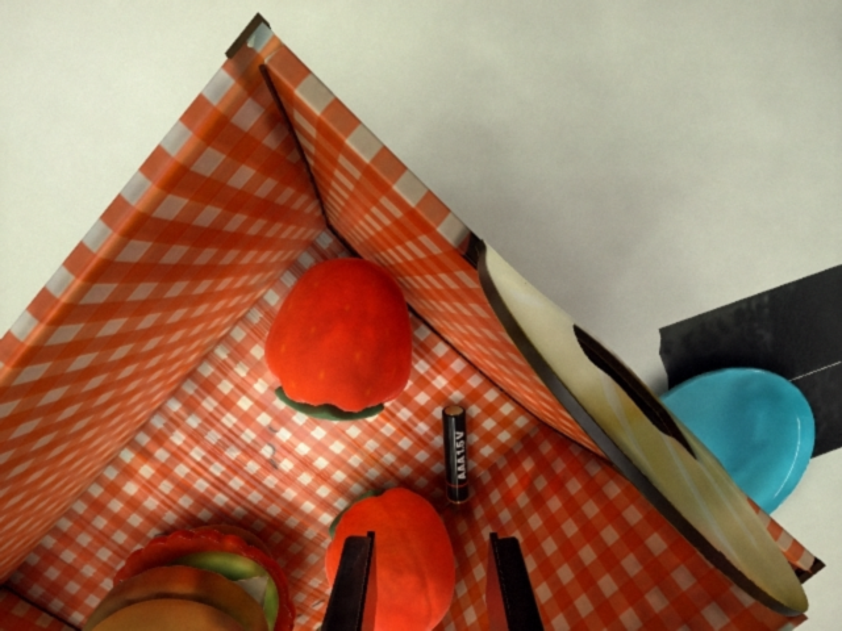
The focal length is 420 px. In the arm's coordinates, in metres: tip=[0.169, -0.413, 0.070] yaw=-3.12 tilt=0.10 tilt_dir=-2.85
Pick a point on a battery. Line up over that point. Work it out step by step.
Battery: pixel (454, 490)
Where the gripper would land: (409, 407)
Gap right in the image ~ 0.019 m
Gap up in the image ~ -0.036 m
Image right, in the arm's axes = (cos(yaw), sin(yaw)) = (cos(-3.12), sin(-3.12)) = (-1.000, -0.022)
Image up, in the arm's axes = (-sin(yaw), cos(yaw)) = (0.022, -1.000)
Move = gap right * image right + gap up * image up = 0.019 * (-1.000, -0.022) + (-0.036) * (0.022, -1.000) = (-0.020, 0.036) m
Goal = tip + move = (0.169, -0.413) + (-0.020, 0.036) = (0.149, -0.377) m
Distance to move = sqrt((-0.020)**2 + 0.036**2) = 0.041 m
Lined up before moving (within 0.02 m)? 0.041 >= 0.02, so no
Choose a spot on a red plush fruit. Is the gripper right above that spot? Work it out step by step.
Red plush fruit: pixel (338, 321)
Where the gripper would land: (409, 407)
Gap right in the image ~ -0.023 m
Gap up in the image ~ 0.053 m
Image right, in the arm's axes = (cos(yaw), sin(yaw)) = (cos(-3.12), sin(-3.12)) = (-1.000, -0.022)
Image up, in the arm's axes = (-sin(yaw), cos(yaw)) = (0.022, -1.000)
Move = gap right * image right + gap up * image up = -0.023 * (-1.000, -0.022) + 0.053 * (0.022, -1.000) = (0.024, -0.052) m
Goal = tip + move = (0.169, -0.413) + (0.024, -0.052) = (0.193, -0.465) m
Distance to move = sqrt(0.024**2 + (-0.052)**2) = 0.057 m
Lined up (within 0.02 m)? 0.057 >= 0.02, so no
